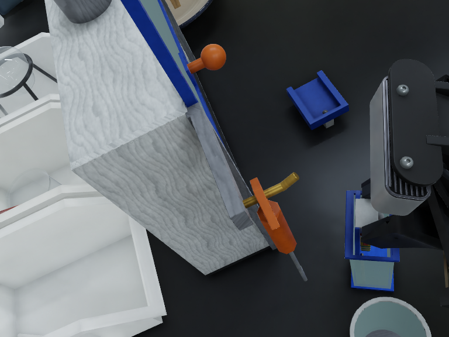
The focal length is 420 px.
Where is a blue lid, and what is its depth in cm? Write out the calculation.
Position in the image: (321, 109)
Endpoints: (306, 83), (334, 124)
Span in the image = √((334 − 306)² + (124 − 83)²) = 50 px
Actual span ≈ 6.8 cm
Distance from the camera = focal length × actual span / span in the image = 420 × 6.8 / 50 = 57.1 cm
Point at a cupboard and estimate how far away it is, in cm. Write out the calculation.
Position in the image: (111, 65)
Endpoints: (68, 153), (214, 115)
Span in the image = √((214 − 68)² + (153 − 115)²) = 151 px
Actual span ≈ 11.8 cm
Distance from the camera = focal length × actual span / span in the image = 420 × 11.8 / 151 = 32.8 cm
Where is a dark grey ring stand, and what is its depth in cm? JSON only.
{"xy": [24, 79], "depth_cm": 58.2}
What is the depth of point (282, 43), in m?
0.64
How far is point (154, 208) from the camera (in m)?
0.34
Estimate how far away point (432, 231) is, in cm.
26.8
